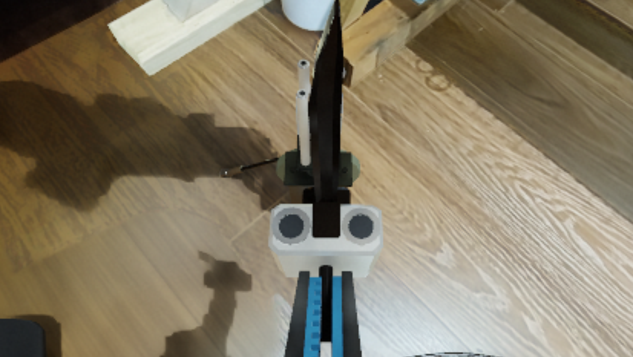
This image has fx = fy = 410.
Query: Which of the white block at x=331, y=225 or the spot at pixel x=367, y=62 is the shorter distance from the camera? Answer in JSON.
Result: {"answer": "white block at x=331, y=225"}
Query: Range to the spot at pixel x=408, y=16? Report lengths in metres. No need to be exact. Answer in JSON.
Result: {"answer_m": 0.57}
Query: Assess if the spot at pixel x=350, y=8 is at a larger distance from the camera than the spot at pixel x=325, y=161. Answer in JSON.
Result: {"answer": true}
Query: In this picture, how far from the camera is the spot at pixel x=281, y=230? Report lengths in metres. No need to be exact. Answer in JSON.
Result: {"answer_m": 0.13}
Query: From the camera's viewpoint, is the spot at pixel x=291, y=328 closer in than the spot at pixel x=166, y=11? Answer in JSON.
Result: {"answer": true}
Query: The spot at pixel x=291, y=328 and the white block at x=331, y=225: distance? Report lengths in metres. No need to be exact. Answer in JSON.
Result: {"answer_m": 0.03}
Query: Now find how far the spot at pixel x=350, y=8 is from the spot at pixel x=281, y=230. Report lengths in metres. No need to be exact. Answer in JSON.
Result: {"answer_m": 0.47}
